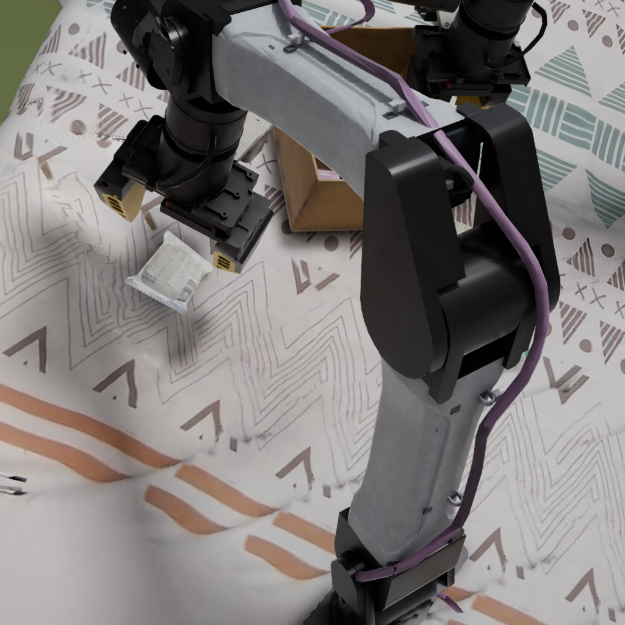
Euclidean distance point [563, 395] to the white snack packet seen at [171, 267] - 387 mm
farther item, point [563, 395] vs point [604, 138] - Point [604, 138]
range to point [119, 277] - 970 mm
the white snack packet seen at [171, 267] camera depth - 969 mm
